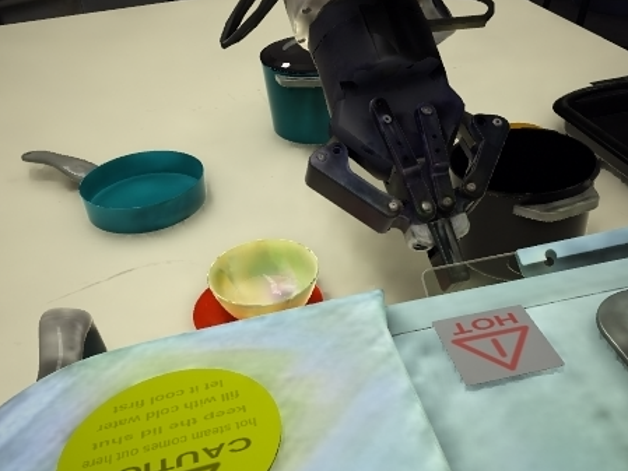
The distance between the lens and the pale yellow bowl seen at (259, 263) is 57.9cm.
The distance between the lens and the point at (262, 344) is 22.0cm.
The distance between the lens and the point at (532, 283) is 24.5cm.
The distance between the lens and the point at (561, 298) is 23.6cm.
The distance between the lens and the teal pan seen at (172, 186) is 72.8cm.
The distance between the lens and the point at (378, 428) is 18.8cm.
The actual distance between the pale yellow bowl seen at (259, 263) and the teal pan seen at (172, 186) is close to 19.0cm.
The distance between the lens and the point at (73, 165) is 73.6cm.
